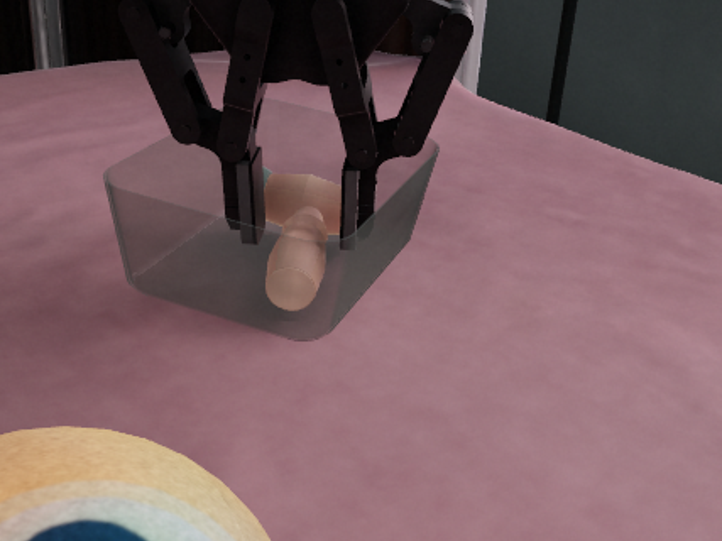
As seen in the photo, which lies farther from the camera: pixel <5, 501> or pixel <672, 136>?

It would be pixel <672, 136>.

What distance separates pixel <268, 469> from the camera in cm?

Approximately 29.6cm.

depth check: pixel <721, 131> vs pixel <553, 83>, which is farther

pixel <721, 131>

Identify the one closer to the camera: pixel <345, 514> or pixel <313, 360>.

Going with pixel <345, 514>.

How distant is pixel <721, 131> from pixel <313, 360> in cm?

Close to 188.1cm.

